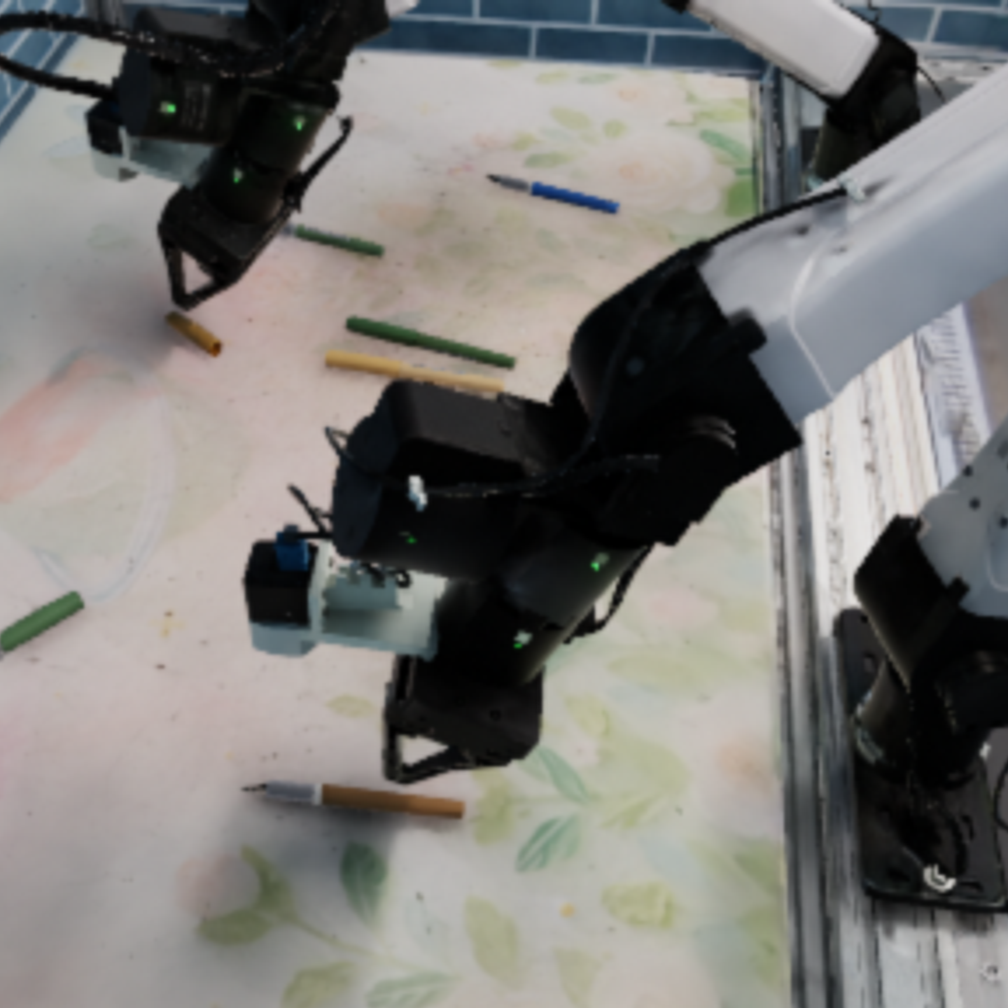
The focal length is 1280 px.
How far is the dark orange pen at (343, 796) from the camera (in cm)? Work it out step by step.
Real span ≈ 11.9 cm
Edge pixels: (252, 786), (465, 810)
Apparent span = √((465 - 252)² + (810 - 786)²) = 214 px
Depth = focal length × real span / apparent span = 1280 × 11.9 / 214 = 71.2 cm
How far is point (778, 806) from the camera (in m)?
0.717
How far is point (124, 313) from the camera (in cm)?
103.5
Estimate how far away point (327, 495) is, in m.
0.888
